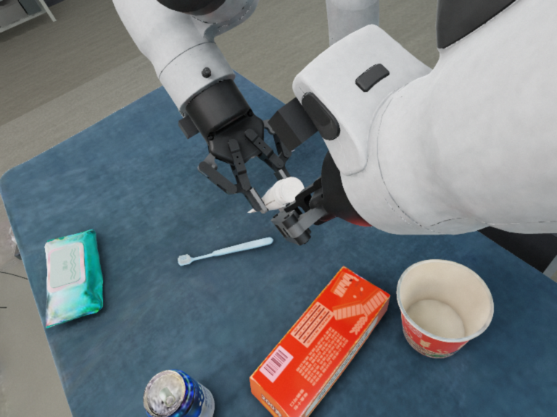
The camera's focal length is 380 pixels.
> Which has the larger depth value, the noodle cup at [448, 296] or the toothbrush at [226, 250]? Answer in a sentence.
It's the toothbrush.
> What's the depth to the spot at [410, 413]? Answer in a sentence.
The spot at [410, 413] sits about 504 mm away.
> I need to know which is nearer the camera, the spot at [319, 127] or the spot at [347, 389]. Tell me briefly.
Closer: the spot at [319, 127]
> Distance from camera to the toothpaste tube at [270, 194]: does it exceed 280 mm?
Yes.
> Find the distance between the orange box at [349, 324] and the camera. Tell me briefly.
About 540 mm from the camera.
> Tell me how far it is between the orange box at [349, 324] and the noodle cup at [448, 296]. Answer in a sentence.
They're about 156 mm apart.
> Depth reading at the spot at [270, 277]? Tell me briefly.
Depth: 669 mm.
